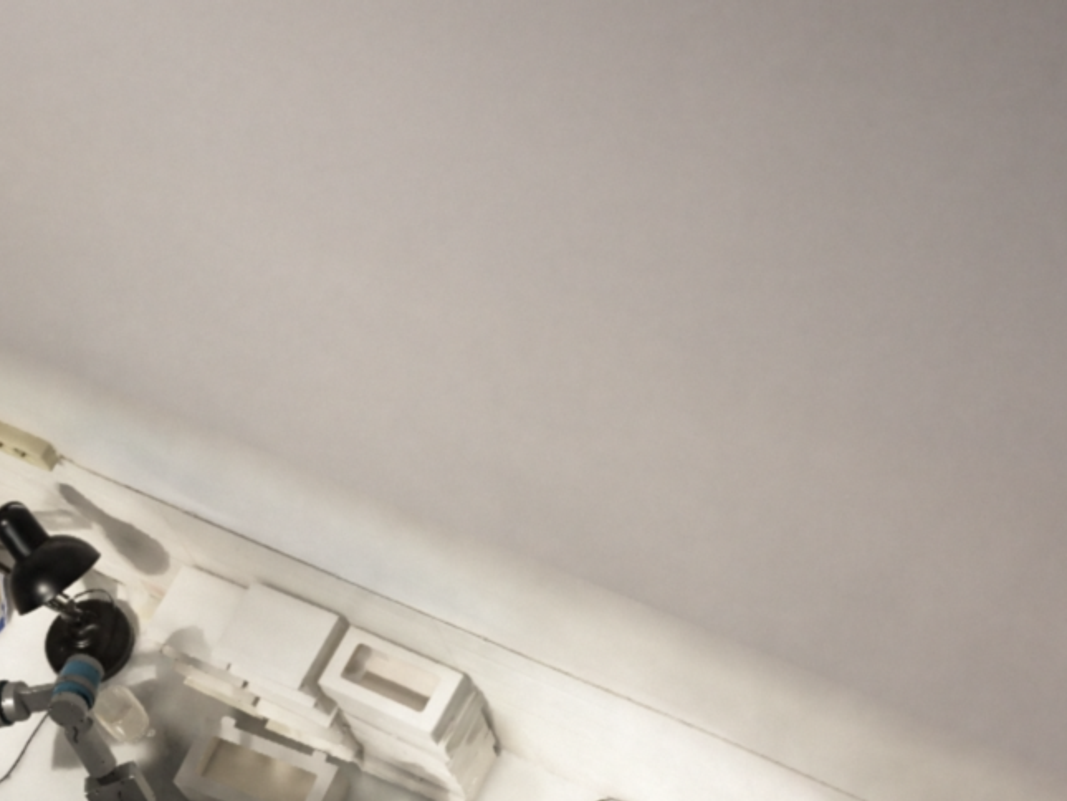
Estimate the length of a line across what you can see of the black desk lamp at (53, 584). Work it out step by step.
Real size ~ 15.7 cm
Endpoints: (18, 613), (97, 550)
Apparent size = sqrt((97 - 18)**2 + (613 - 550)**2) = 101 px
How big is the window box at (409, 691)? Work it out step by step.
Real size ~ 21.3 cm
Endpoints: (332, 657), (456, 713)
Apparent size = sqrt((456 - 332)**2 + (713 - 657)**2) = 136 px
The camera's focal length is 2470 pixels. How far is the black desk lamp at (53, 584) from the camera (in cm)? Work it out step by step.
Depth = focal length * real size / apparent size = 2470 * 15.7 / 101 = 384.0 cm
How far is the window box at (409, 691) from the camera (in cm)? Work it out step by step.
Depth = focal length * real size / apparent size = 2470 * 21.3 / 136 = 386.8 cm
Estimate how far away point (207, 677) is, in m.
4.068
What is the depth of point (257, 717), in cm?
409.8
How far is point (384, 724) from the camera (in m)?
3.841
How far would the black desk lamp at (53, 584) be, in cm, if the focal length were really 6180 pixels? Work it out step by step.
Depth = focal length * real size / apparent size = 6180 * 15.7 / 101 = 960.7 cm
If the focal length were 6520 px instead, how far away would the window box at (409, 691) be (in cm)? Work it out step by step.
Depth = focal length * real size / apparent size = 6520 * 21.3 / 136 = 1021.1 cm
